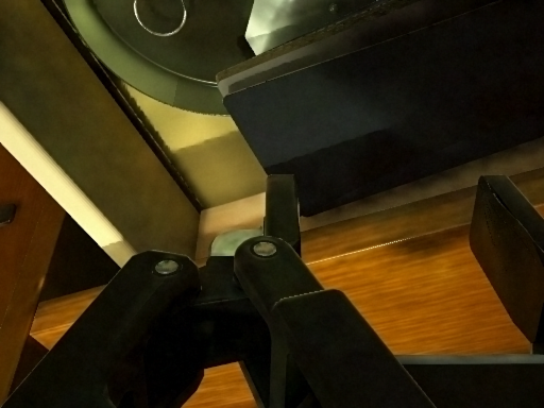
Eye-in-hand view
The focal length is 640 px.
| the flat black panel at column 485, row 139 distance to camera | 29 cm |
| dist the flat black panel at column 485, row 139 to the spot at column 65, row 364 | 24 cm |
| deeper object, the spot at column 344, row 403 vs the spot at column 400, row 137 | the spot at column 400, row 137 |
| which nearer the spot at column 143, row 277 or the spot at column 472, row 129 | the spot at column 143, row 277 |
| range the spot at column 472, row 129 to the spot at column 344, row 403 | 22 cm |
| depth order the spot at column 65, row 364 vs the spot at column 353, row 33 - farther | the spot at column 353, row 33 |
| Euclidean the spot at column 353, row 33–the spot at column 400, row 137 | 5 cm |
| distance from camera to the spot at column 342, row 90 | 25 cm |
